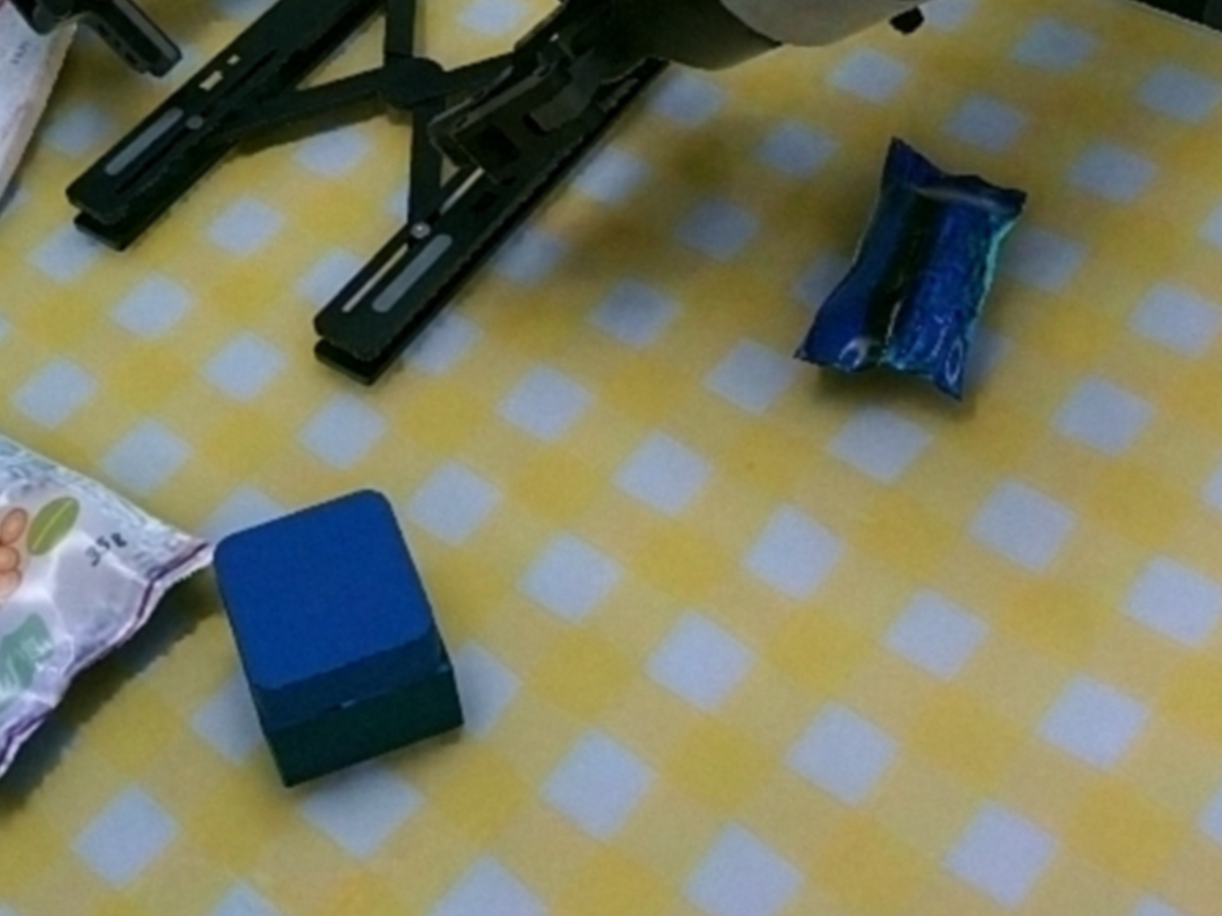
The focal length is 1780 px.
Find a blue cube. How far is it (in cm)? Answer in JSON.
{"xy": [367, 663], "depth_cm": 54.1}
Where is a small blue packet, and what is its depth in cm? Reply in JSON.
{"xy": [928, 307], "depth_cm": 63.1}
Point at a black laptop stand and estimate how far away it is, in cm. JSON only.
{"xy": [334, 4], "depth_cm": 80.7}
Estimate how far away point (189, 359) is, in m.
0.707
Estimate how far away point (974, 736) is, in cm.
55.8
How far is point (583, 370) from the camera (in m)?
0.675
